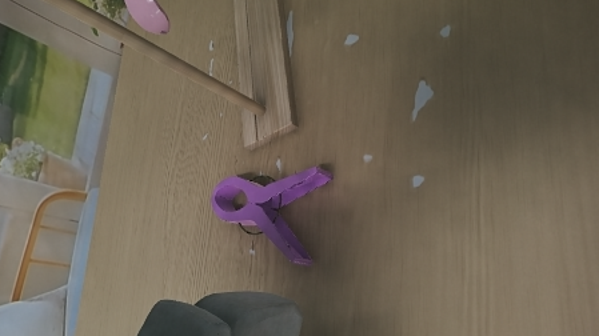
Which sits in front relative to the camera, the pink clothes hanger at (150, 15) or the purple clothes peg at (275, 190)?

the pink clothes hanger

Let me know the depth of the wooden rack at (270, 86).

0.580 metres

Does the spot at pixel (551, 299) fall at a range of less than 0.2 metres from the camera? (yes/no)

no

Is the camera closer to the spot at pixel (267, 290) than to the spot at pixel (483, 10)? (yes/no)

no

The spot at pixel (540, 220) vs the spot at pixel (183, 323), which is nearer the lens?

the spot at pixel (183, 323)

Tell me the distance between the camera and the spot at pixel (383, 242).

0.451 metres

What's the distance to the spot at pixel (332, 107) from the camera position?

0.530 metres

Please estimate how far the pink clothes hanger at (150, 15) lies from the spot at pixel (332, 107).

0.221 metres

